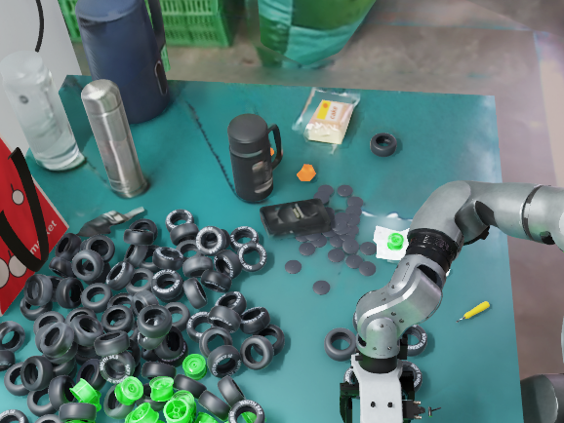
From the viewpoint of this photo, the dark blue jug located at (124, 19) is 1247 millimetres away.
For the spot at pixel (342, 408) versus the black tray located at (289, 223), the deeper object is the black tray located at (289, 223).
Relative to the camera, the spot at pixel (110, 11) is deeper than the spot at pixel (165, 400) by 268 millimetres.
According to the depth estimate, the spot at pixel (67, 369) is 1021 millimetres from the camera.
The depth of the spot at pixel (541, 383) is 1039 millimetres.
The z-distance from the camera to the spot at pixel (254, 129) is 1163 millimetres.
